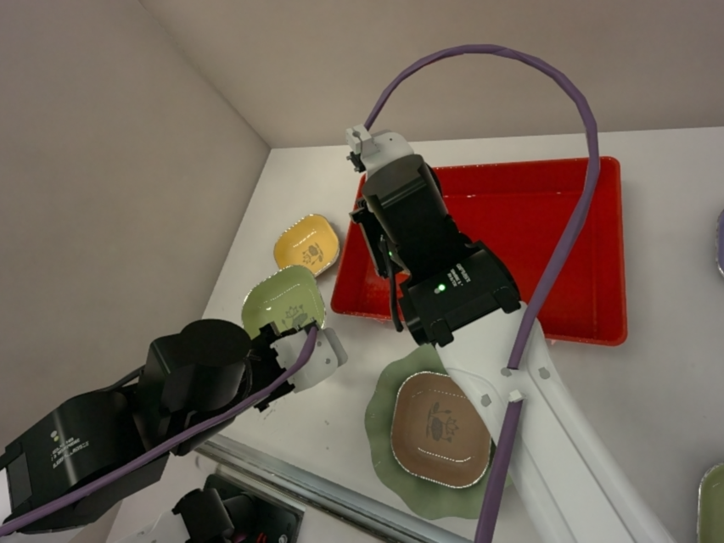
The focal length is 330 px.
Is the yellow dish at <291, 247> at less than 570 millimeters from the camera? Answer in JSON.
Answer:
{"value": false}
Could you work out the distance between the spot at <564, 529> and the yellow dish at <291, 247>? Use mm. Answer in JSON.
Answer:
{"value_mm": 698}
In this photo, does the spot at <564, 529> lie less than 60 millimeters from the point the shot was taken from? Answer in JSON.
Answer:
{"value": false}
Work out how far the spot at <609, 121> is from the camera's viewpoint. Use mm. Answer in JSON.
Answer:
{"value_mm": 561}
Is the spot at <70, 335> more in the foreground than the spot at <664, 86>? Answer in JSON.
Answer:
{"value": false}
